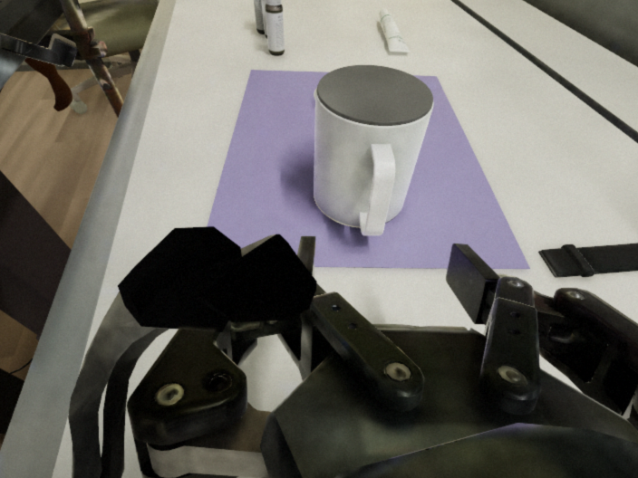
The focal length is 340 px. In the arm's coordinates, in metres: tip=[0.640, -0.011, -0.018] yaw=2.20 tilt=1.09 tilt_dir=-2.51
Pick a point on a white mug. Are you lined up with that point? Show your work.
White mug: pixel (380, 163)
Spot straight below the gripper: (361, 319)
Gap right in the image: about 0.004 m
Gap up in the image: about 0.065 m
Image right, in the arm's axes = (cos(yaw), sin(yaw)) = (cos(2.20), sin(2.20)) = (-0.589, 0.808)
Image up, in the arm's axes = (-sin(yaw), cos(yaw)) = (-0.808, -0.589)
Move = gap right * image right + gap up * image up = 0.004 * (-0.589, 0.808) + 0.065 * (-0.808, -0.589) = (-0.055, -0.035) m
Target = tip + move = (0.640, -0.011) + (-0.055, -0.035) = (0.585, -0.046) m
Distance to move = sqrt((-0.055)^2 + (-0.035)^2) = 0.065 m
Lined up (within 0.02 m)? 0.065 >= 0.02, so no
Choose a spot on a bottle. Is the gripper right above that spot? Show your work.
Bottle: pixel (275, 33)
Spot straight below the gripper: (361, 319)
Gap right in the image: about -0.107 m
Gap up in the image: about 0.417 m
Image right, in the arm's axes = (cos(yaw), sin(yaw)) = (cos(2.20), sin(2.20)) = (-0.589, 0.808)
Image up, in the arm's axes = (-sin(yaw), cos(yaw)) = (-0.808, -0.589)
Move = gap right * image right + gap up * image up = -0.107 * (-0.589, 0.808) + 0.417 * (-0.808, -0.589) = (-0.274, -0.332) m
Target = tip + move = (0.640, -0.011) + (-0.274, -0.332) = (0.366, -0.343) m
Distance to move = sqrt((-0.274)^2 + (-0.332)^2) = 0.430 m
Lined up (within 0.02 m)? 0.430 >= 0.02, so no
